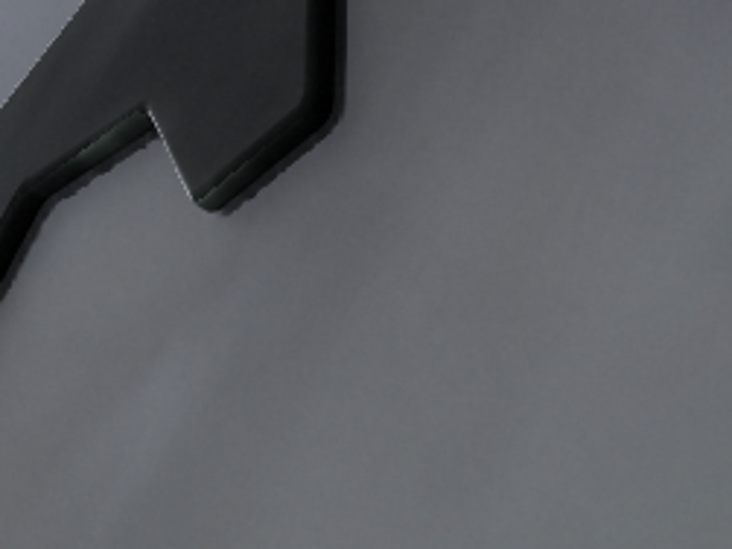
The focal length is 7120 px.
camera to point (523,182) distance pls
Spell it out.
Sixty centimetres.
How far does the camera sit from point (610,270)? Spell it out.
Fifty-seven centimetres.
How far off is point (196,68) from point (610,270)? Spell it out.
Eleven centimetres.
Give the depth of point (196,68) relative to the camera. Spell it out.
Sixty-seven centimetres.
